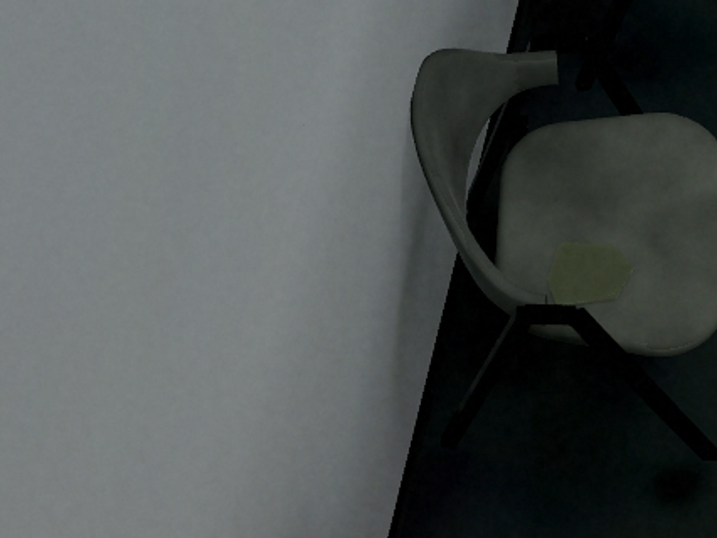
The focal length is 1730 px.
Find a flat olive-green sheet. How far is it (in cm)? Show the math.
Location: (574, 286)
Edge pixels: (549, 273), (630, 273)
Apparent size = 630 - 549 = 81 px
True size ≈ 12.8 cm
Distance from the camera = focal length × true size / apparent size = 1730 × 12.8 / 81 = 273.4 cm
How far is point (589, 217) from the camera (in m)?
2.815
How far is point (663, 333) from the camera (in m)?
2.701
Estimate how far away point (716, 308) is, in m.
2.710
